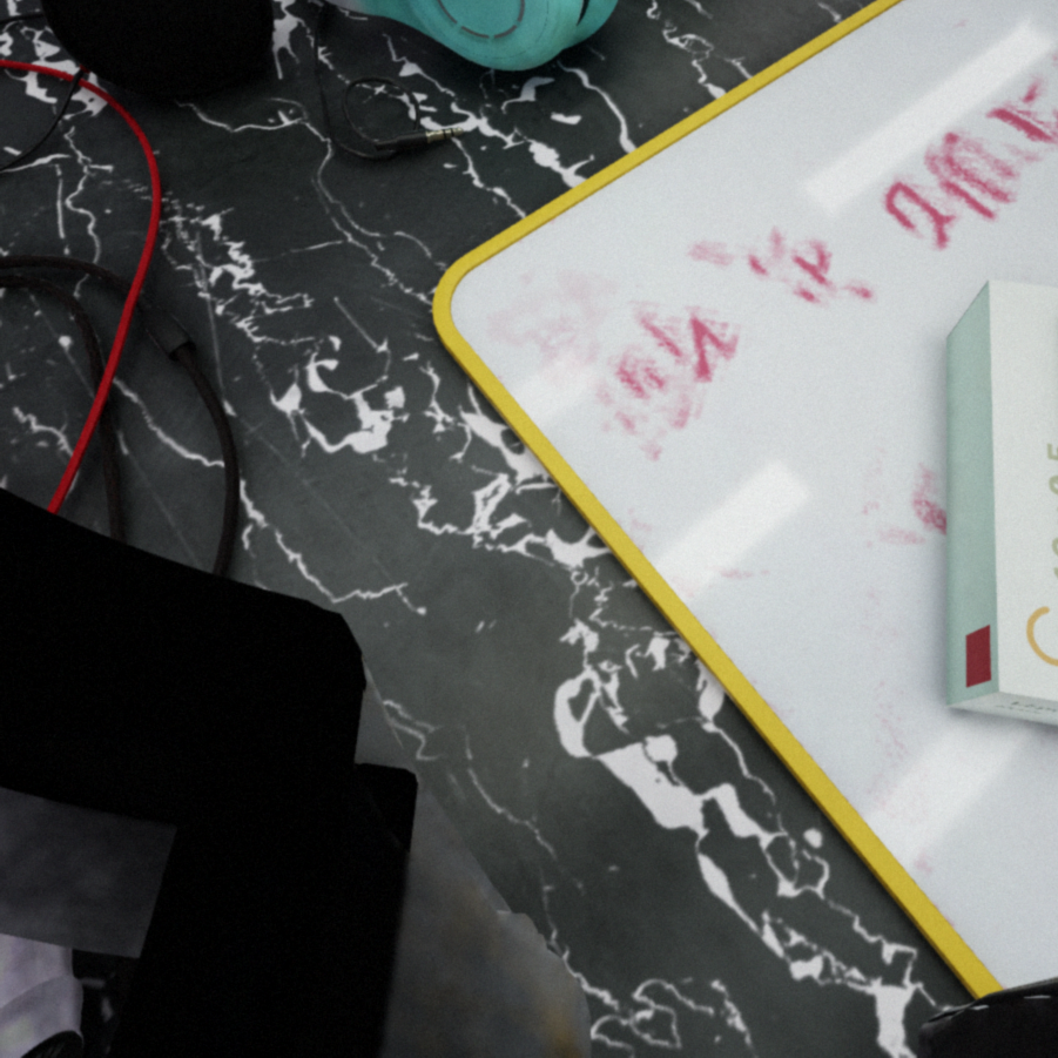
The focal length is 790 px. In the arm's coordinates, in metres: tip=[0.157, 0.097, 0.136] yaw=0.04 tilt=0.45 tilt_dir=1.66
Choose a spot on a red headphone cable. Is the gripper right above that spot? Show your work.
Red headphone cable: pixel (106, 378)
Going straight down, the gripper lands at: (661, 852)
Gap right in the picture ≈ -0.170 m
Gap up in the picture ≈ 0.133 m
Picture right, in the arm's axes = (cos(yaw), sin(yaw)) = (cos(0.04), sin(0.04)) = (0.999, 0.040)
Picture up, in the arm's axes = (-sin(yaw), cos(yaw)) = (-0.040, 0.999)
Move = gap right × picture right + gap up × picture up = -0.170 × (0.999, 0.040) + 0.133 × (-0.040, 0.999) = (-0.175, 0.126) m
Target = tip + move = (0.157, 0.097) + (-0.175, 0.126) = (-0.018, 0.223) m
Length of the move = √((-0.175)² + 0.126²) = 0.216 m
Lined up (within 0.02 m)? 0.216 ≥ 0.02, so no
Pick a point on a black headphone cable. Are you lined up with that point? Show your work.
Black headphone cable: pixel (396, 142)
Going straight down, the gripper lands at: (661, 852)
Gap right in the picture ≈ -0.089 m
Gap up in the picture ≈ 0.231 m
Picture right, in the arm's axes = (cos(yaw), sin(yaw)) = (cos(0.04), sin(0.04)) = (0.999, 0.040)
Picture up, in the arm's axes = (-sin(yaw), cos(yaw)) = (-0.040, 0.999)
Move = gap right × picture right + gap up × picture up = -0.089 × (0.999, 0.040) + 0.231 × (-0.040, 0.999) = (-0.098, 0.227) m
Target = tip + move = (0.157, 0.097) + (-0.098, 0.227) = (0.059, 0.324) m
Length of the move = √((-0.098)² + 0.227²) = 0.247 m
Lined up (within 0.02 m)? 0.247 ≥ 0.02, so no
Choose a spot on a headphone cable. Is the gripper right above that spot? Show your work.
Headphone cable: pixel (153, 316)
Going straight down, the gripper lands at: (661, 852)
Gap right in the picture ≈ -0.161 m
Gap up in the picture ≈ 0.157 m
Picture right, in the arm's axes = (cos(yaw), sin(yaw)) = (cos(0.04), sin(0.04)) = (0.999, 0.040)
Picture up, in the arm's axes = (-sin(yaw), cos(yaw)) = (-0.040, 0.999)
Move = gap right × picture right + gap up × picture up = -0.161 × (0.999, 0.040) + 0.157 × (-0.040, 0.999) = (-0.167, 0.150) m
Target = tip + move = (0.157, 0.097) + (-0.167, 0.150) = (-0.010, 0.247) m
Length of the move = √((-0.167)² + 0.150²) = 0.224 m
Lined up (within 0.02 m)? 0.224 ≥ 0.02, so no
